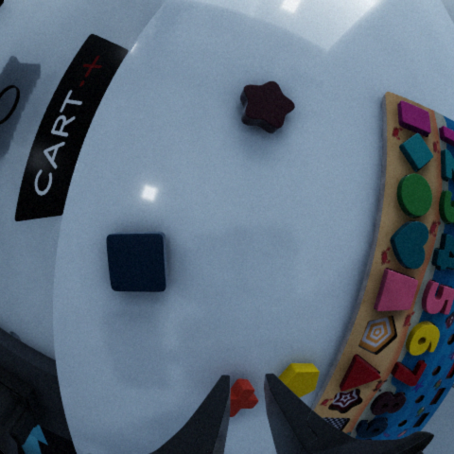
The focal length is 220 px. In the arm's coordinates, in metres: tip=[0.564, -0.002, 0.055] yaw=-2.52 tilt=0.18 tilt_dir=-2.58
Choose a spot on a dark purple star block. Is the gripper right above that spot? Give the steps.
Dark purple star block: at (272, 105)
Going straight down, the gripper lands at: (231, 337)
Gap right in the picture ≈ 0.023 m
Gap up in the picture ≈ 0.145 m
Picture right, in the arm's axes = (cos(yaw), sin(yaw)) = (cos(-2.52), sin(-2.52)) = (-0.813, -0.582)
Picture up, in the arm's axes = (-sin(yaw), cos(yaw)) = (0.582, -0.813)
Move = gap right · picture right + gap up · picture up = 0.023 · (-0.813, -0.582) + 0.145 · (0.582, -0.813) = (0.066, -0.131) m
Goal = tip + move = (0.564, -0.002) + (0.066, -0.131) = (0.630, -0.133) m
Distance to move = √(0.066² + (-0.131)²) = 0.147 m
Lined up (within 0.02 m)? 0.147 ≥ 0.02, so no
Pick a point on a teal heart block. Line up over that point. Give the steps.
Teal heart block: at (414, 255)
Going straight down, the gripper lands at: (231, 337)
Gap right in the picture ≈ 0.133 m
Gap up in the picture ≈ 0.052 m
Picture right, in the arm's axes = (cos(yaw), sin(yaw)) = (cos(-2.52), sin(-2.52)) = (-0.813, -0.582)
Picture up, in the arm's axes = (-sin(yaw), cos(yaw)) = (0.582, -0.813)
Move = gap right · picture right + gap up · picture up = 0.133 · (-0.813, -0.582) + 0.052 · (0.582, -0.813) = (-0.078, -0.120) m
Goal = tip + move = (0.564, -0.002) + (-0.078, -0.120) = (0.486, -0.122) m
Distance to move = √((-0.078)² + (-0.120)²) = 0.143 m
Lined up before the move (within 0.02 m)? 0.143 ≥ 0.02, so no
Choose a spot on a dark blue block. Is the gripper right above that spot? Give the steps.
Dark blue block: at (126, 258)
Going straight down, the gripper lands at: (231, 337)
Gap right in the picture ≈ -0.058 m
Gap up in the picture ≈ 0.059 m
Picture right, in the arm's axes = (cos(yaw), sin(yaw)) = (cos(-2.52), sin(-2.52)) = (-0.813, -0.582)
Picture up, in the arm's axes = (-sin(yaw), cos(yaw)) = (0.582, -0.813)
Move = gap right · picture right + gap up · picture up = -0.058 · (-0.813, -0.582) + 0.059 · (0.582, -0.813) = (0.081, -0.014) m
Goal = tip + move = (0.564, -0.002) + (0.081, -0.014) = (0.645, -0.016) m
Distance to move = √(0.081² + (-0.014)²) = 0.082 m
Lined up (within 0.02 m)? 0.082 ≥ 0.02, so no
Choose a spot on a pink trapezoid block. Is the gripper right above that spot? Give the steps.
Pink trapezoid block: at (394, 290)
Going straight down, the gripper lands at: (231, 337)
Gap right in the picture ≈ 0.118 m
Gap up in the picture ≈ 0.026 m
Picture right, in the arm's axes = (cos(yaw), sin(yaw)) = (cos(-2.52), sin(-2.52)) = (-0.813, -0.582)
Picture up, in the arm's axes = (-sin(yaw), cos(yaw)) = (0.582, -0.813)
Move = gap right · picture right + gap up · picture up = 0.118 · (-0.813, -0.582) + 0.026 · (0.582, -0.813) = (-0.081, -0.090) m
Goal = tip + move = (0.564, -0.002) + (-0.081, -0.090) = (0.483, -0.092) m
Distance to move = √((-0.081)² + (-0.090)²) = 0.121 m
Lined up (within 0.02 m)? 0.121 ≥ 0.02, so no
